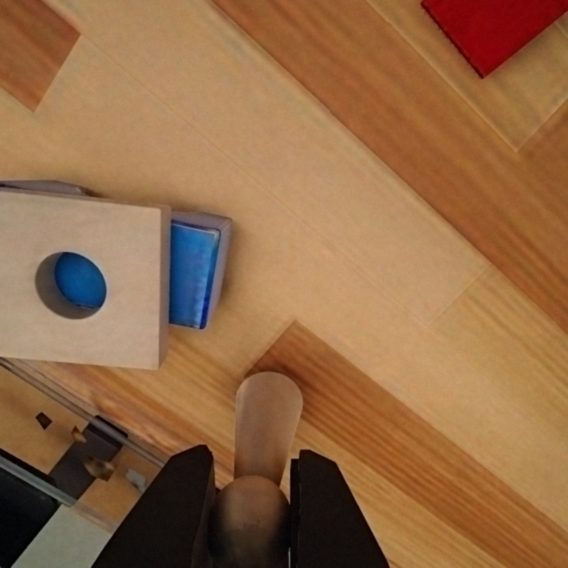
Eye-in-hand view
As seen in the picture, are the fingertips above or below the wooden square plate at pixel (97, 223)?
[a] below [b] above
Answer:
a
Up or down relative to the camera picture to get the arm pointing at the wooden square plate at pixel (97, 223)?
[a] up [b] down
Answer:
a
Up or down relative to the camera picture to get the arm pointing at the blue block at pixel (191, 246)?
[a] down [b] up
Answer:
b
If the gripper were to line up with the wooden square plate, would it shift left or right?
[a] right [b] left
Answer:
b
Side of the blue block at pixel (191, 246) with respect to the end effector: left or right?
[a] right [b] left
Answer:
b
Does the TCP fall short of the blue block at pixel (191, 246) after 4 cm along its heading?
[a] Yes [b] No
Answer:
b
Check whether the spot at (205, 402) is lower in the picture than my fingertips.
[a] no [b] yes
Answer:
a
